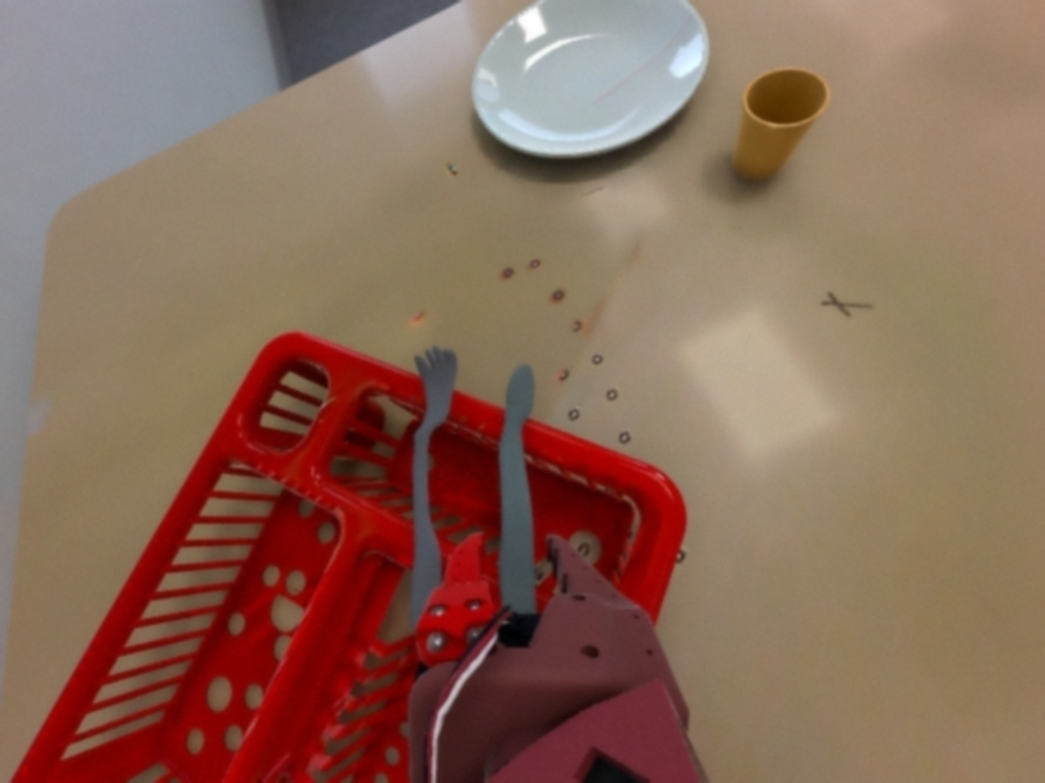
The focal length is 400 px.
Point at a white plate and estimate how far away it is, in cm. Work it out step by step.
Location: (569, 53)
Edge pixels: (473, 79), (701, 79)
Span in pixels = 701 - 473 = 228 px
Physical span: about 19.4 cm
Distance from the camera = focal length * physical span / span in pixels = 400 * 19.4 / 228 = 34.0 cm
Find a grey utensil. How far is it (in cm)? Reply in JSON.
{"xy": [521, 581], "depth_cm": 18.5}
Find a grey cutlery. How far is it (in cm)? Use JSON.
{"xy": [423, 568], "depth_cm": 19.5}
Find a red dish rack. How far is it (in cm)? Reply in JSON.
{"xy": [337, 628], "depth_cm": 20.8}
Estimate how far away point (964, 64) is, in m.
0.292
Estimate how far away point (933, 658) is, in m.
0.202
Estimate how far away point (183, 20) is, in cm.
107.0
